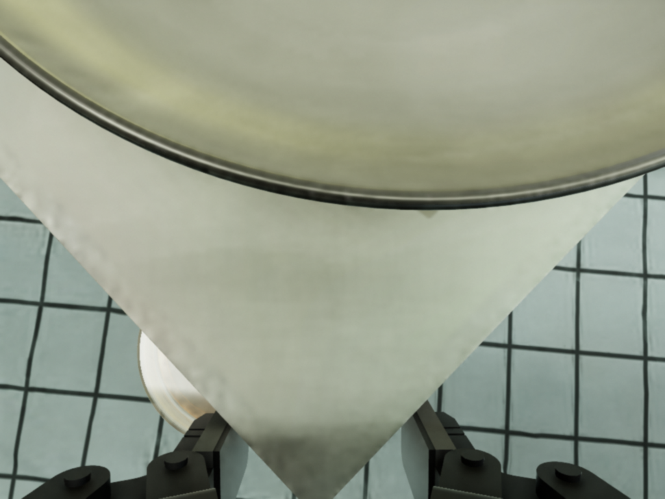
- pixel (0, 449) depth value: 26 cm
- pixel (352, 383) depth value: 13 cm
- pixel (356, 208) depth value: 13 cm
- pixel (493, 474) depth value: 10 cm
- pixel (280, 213) depth value: 13 cm
- pixel (227, 43) depth value: 6 cm
- pixel (626, 19) z-depth: 6 cm
- d(pixel (227, 43), pixel (0, 449)): 29 cm
